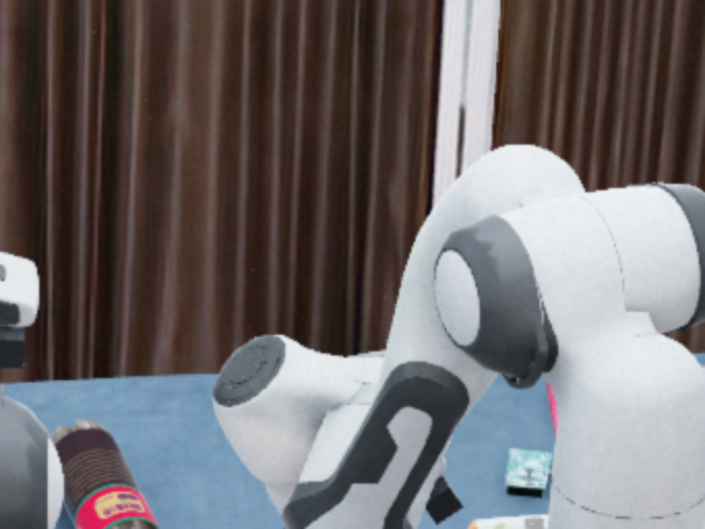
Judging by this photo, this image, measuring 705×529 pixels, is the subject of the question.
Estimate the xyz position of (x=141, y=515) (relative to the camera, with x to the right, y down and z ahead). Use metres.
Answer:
(-0.175, 0.208, 4.719)

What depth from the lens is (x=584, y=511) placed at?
393.4 centimetres

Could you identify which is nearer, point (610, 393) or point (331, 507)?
point (610, 393)

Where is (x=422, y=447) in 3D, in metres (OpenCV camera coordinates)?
(0.051, 0.134, 4.156)

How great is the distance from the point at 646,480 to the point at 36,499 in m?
0.449

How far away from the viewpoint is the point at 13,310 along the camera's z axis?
4218 mm

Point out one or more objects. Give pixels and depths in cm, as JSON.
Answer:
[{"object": "dark drink bottle", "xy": [87, 461], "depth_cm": 477.5}]

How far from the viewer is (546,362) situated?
3.925m

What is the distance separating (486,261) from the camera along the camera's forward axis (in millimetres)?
3905

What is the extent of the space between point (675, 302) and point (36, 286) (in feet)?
1.775

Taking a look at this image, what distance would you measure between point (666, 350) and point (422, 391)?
262mm

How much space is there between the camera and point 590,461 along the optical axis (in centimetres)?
391.6

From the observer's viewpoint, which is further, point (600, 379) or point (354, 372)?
point (354, 372)

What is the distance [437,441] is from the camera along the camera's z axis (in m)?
4.148

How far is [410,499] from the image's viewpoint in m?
4.200

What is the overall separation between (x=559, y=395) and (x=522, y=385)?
27mm

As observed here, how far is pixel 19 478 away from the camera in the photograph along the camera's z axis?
3719 mm
